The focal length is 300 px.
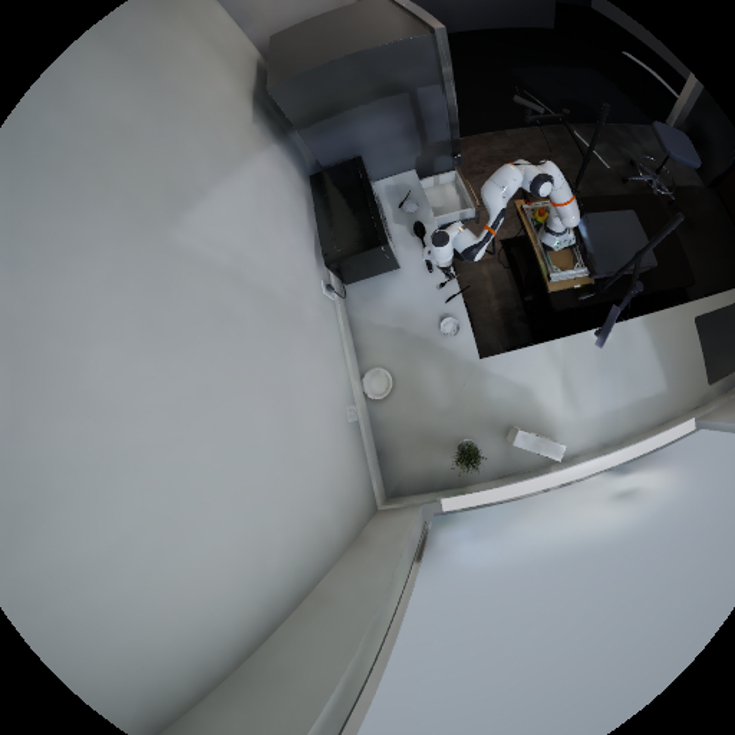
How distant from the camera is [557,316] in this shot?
6.581ft

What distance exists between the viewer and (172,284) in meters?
0.52

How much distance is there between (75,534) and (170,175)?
757mm

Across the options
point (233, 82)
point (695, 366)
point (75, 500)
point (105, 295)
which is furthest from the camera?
point (695, 366)

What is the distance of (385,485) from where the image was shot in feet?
4.74

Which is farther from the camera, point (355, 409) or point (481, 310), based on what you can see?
point (481, 310)

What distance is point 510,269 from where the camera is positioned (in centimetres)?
215.0

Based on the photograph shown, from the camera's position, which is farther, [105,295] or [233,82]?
[233,82]

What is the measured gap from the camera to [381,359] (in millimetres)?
1508

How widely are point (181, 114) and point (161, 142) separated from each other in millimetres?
192

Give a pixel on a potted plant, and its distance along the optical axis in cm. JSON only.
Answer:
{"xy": [470, 455], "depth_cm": 114.4}

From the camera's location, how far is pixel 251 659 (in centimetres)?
37.8

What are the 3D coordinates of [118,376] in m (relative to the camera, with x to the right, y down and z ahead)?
(-0.400, 0.015, 0.370)

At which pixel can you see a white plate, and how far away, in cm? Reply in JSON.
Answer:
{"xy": [379, 379], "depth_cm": 150.0}

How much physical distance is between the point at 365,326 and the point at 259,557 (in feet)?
3.95

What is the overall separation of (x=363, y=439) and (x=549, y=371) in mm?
946

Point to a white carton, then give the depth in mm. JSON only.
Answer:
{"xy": [528, 444], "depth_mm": 1100}

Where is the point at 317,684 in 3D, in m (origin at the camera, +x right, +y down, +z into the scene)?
(-0.087, 0.557, 0.316)

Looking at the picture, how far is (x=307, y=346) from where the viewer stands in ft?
3.57

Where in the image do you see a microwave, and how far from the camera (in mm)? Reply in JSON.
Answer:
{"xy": [346, 193], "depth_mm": 1316}

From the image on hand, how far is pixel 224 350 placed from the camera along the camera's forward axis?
65.1cm
